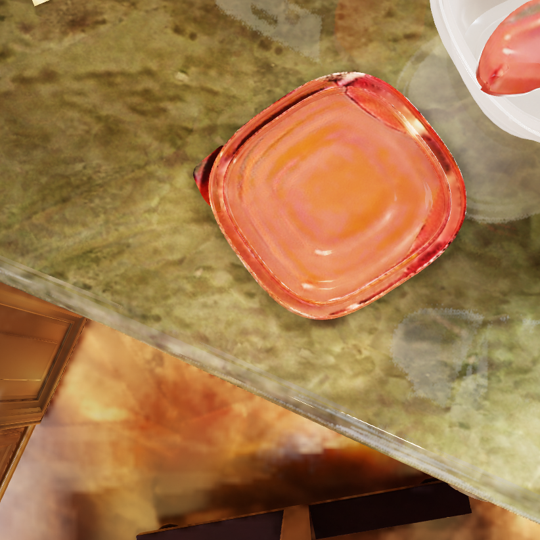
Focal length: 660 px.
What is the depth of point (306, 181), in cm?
47.0
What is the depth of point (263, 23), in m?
0.491
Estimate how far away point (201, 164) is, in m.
0.482
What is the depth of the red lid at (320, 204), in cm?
46.9
